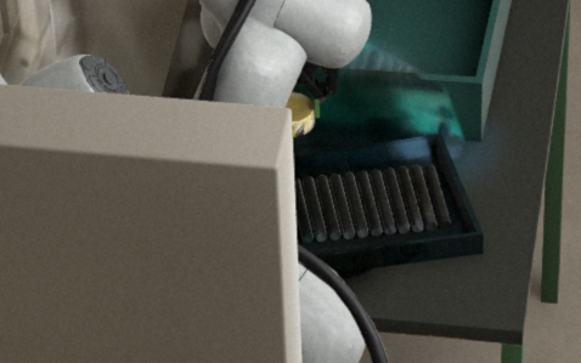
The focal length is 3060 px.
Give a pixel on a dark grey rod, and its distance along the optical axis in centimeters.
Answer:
[406, 189], 451.2 centimeters

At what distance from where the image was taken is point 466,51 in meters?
4.754

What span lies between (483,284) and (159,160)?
5.309 ft

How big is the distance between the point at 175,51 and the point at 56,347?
178.0 cm

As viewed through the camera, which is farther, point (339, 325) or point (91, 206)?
point (339, 325)

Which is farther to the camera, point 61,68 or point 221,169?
point 61,68

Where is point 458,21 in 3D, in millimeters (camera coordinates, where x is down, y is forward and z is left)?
(-252, 4806, -264)

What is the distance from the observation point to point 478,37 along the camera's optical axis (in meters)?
4.777

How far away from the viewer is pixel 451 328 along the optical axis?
14.258ft

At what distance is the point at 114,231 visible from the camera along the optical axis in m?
2.910

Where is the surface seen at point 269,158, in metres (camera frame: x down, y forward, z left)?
(-0.021, 2.829, 0.020)

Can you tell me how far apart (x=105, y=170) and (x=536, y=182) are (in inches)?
69.74

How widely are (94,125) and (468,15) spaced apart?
2012 millimetres

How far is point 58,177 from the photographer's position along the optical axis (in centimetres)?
287.2

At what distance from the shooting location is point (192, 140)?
285.0cm

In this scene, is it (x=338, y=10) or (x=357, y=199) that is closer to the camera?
(x=338, y=10)

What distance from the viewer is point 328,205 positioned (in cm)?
449.2

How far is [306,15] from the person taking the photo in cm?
379.3
